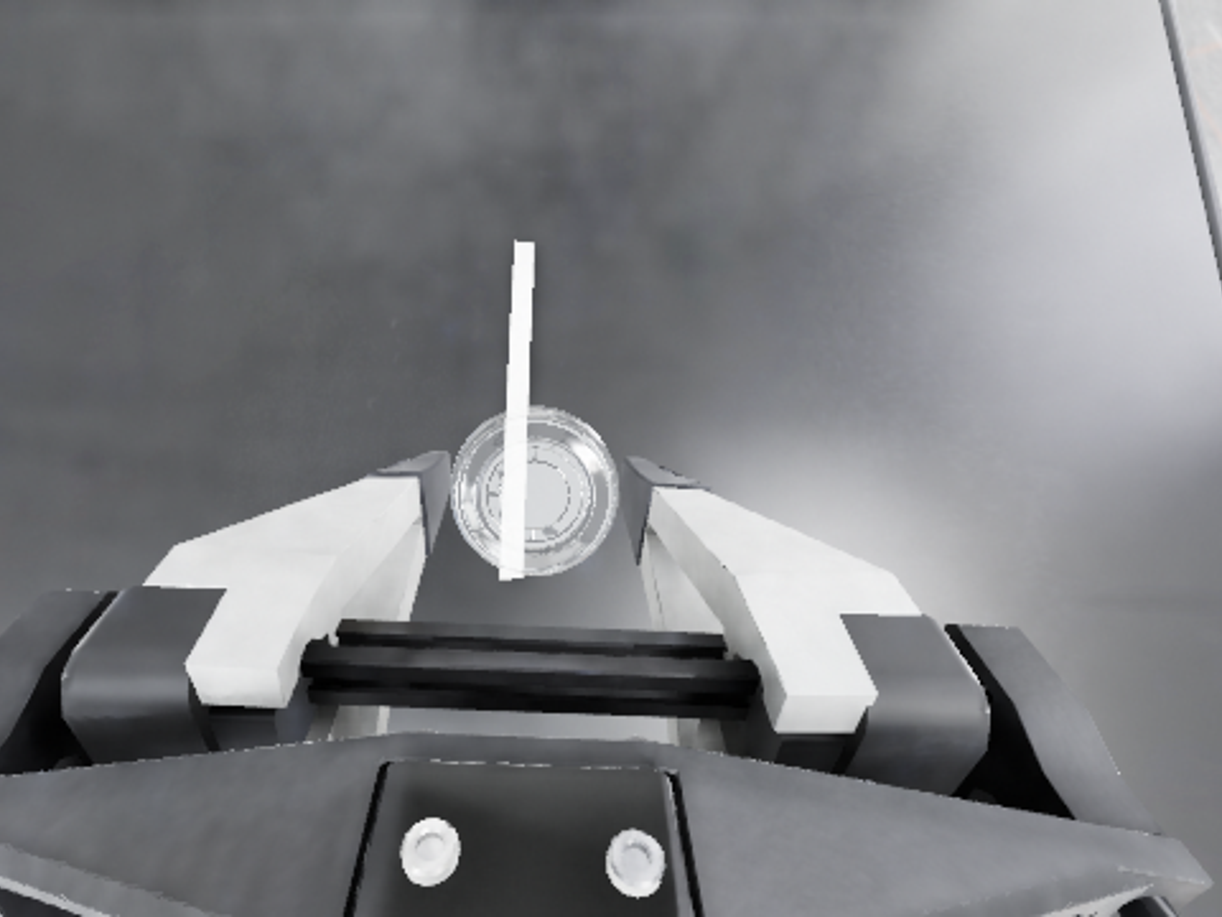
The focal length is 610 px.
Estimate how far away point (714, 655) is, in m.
0.093
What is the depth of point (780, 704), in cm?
7.5
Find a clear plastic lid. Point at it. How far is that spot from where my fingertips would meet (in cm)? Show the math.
Where the fingertips would meet: pixel (535, 486), depth: about 16.7 cm
Clear plastic lid: pixel (535, 497), depth: about 16.7 cm
Forward = object depth - fingertip depth = 16.7 - 16.7 = 0.0 cm
Right of the fingertips: about 0.0 cm
Down from the fingertips: about 0.3 cm
Straight-line distance = sqrt(forward^2 + right^2 + down^2) = sqrt(0.0^2 + 0.0^2 + 0.3^2) = 0.3 cm
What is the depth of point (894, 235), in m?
0.279
